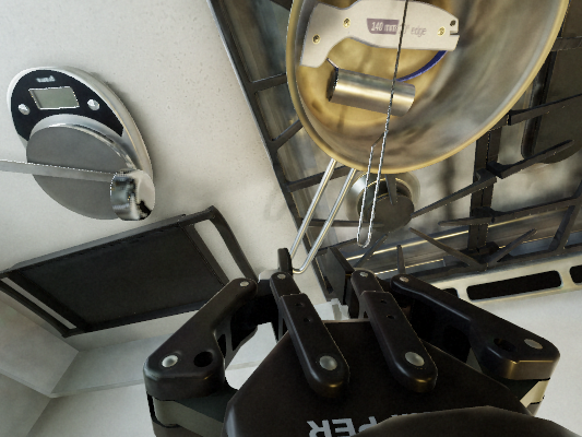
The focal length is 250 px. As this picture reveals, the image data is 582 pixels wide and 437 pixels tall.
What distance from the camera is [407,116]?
278 millimetres

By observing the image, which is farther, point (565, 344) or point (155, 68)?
point (565, 344)

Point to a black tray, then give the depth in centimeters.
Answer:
(101,286), 48.9 centimeters

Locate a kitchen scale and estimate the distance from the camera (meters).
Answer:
[59,113], 0.294 meters

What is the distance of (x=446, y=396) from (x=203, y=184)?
1.231 feet

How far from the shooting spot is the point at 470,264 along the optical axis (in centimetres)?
42.9

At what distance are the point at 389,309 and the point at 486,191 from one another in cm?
39.1

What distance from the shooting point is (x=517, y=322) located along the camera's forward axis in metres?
0.439

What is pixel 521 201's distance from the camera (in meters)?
0.454

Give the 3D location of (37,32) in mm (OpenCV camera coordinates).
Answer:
(-293, -214, 267)

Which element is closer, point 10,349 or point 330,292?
point 330,292

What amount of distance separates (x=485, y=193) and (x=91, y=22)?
561mm

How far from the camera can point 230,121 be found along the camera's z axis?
1.082ft

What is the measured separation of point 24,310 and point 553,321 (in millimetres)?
1079

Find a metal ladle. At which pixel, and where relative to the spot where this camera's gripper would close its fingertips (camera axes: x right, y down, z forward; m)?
[127, 203], offset (-0.202, -0.047, 0.103)

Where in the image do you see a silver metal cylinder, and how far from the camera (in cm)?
[351,95], 24.4 cm

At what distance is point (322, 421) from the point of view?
61mm

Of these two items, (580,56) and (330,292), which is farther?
(330,292)

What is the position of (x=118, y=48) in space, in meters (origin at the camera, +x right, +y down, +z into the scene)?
(-0.205, -0.200, 0.279)

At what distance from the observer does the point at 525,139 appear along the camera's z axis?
0.372 metres

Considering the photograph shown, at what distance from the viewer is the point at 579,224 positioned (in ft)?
1.457
